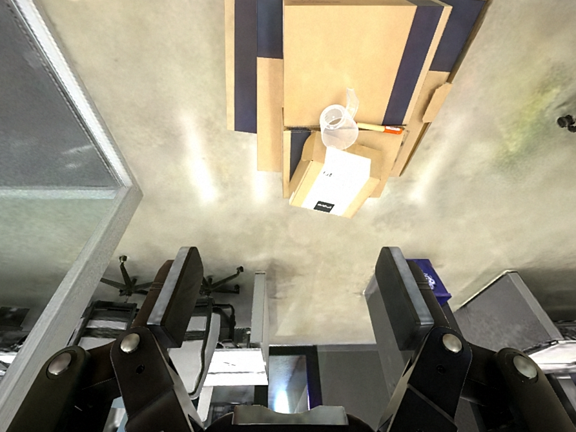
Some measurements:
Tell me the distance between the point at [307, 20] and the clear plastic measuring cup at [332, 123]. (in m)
0.225
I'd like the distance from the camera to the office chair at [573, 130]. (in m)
1.352
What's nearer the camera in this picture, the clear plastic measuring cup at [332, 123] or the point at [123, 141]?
clear plastic measuring cup at [332, 123]
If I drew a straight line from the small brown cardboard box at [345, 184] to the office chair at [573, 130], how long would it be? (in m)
1.570
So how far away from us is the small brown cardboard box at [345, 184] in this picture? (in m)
0.671
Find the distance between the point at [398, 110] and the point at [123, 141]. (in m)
1.493
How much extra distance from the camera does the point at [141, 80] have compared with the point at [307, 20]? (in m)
0.735
